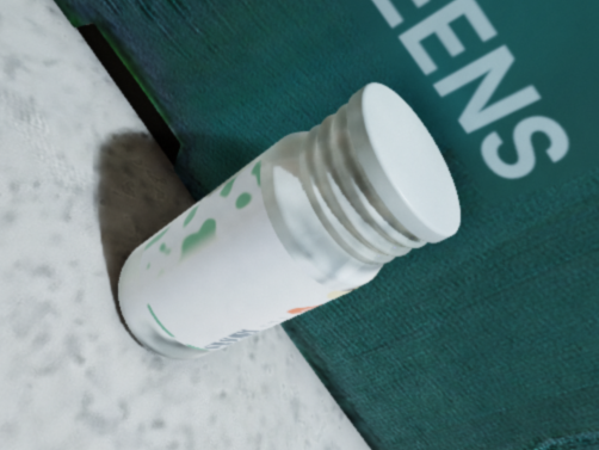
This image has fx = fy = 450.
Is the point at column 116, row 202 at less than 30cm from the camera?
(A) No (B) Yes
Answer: (B) Yes
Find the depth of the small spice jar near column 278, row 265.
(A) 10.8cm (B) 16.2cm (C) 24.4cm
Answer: (A) 10.8cm
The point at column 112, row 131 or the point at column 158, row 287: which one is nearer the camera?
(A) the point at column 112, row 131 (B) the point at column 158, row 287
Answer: (B) the point at column 158, row 287
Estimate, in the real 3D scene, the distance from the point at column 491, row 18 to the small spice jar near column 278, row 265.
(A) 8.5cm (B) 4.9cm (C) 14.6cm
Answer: (A) 8.5cm
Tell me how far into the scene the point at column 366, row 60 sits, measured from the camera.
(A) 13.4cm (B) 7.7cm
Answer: (A) 13.4cm
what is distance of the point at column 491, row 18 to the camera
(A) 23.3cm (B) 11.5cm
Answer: (B) 11.5cm
